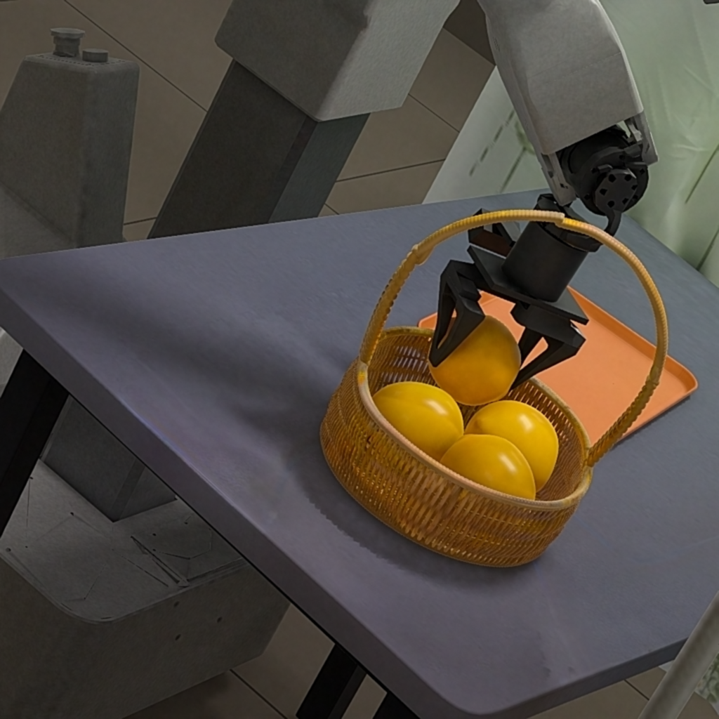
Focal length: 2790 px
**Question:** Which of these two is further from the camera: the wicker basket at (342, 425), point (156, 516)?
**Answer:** point (156, 516)

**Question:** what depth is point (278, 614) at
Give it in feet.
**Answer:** 10.9 feet

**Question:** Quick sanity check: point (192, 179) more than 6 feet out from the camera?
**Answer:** yes

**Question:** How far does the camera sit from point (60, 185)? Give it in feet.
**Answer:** 10.1 feet

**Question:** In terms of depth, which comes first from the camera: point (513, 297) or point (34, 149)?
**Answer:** point (513, 297)

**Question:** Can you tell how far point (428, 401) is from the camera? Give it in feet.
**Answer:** 7.7 feet

